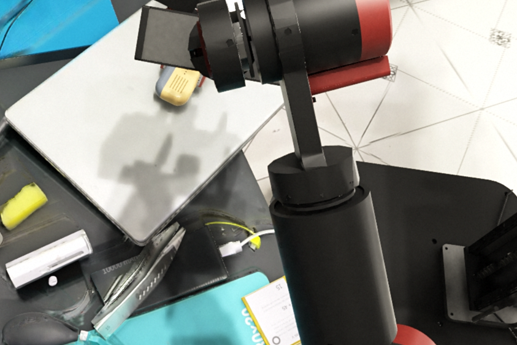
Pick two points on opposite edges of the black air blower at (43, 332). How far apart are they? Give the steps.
Actual size: about 8.4 cm
Endpoints: (1, 332), (78, 332)
Apparent size = 78 - 1 = 77 px
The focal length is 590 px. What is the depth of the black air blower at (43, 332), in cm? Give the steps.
Distance = focal length * actual size / apparent size = 590 * 8.4 / 77 = 64.4 cm
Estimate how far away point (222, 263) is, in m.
0.72
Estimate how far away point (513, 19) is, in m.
2.13
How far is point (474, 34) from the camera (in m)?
2.08
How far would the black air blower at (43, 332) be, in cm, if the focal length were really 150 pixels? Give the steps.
Distance = focal length * actual size / apparent size = 150 * 8.4 / 77 = 16.4 cm
